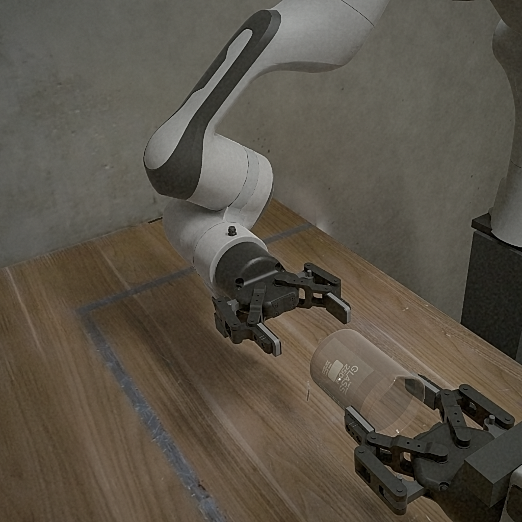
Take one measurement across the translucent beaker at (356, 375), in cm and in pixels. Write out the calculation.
Real size: about 11.6 cm
Opposite edges: (317, 346), (414, 418)
Apparent size = sqrt((414 - 317)^2 + (418 - 346)^2) = 121 px
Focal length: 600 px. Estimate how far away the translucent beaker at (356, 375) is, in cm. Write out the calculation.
Distance from the camera = focal length * real size / apparent size = 600 * 11.6 / 121 = 57.5 cm
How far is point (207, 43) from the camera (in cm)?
118.0
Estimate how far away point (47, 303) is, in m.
1.045
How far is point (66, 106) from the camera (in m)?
1.096
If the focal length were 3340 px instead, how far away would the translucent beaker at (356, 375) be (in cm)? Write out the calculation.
Distance from the camera = focal length * real size / apparent size = 3340 * 11.6 / 121 = 320.2 cm
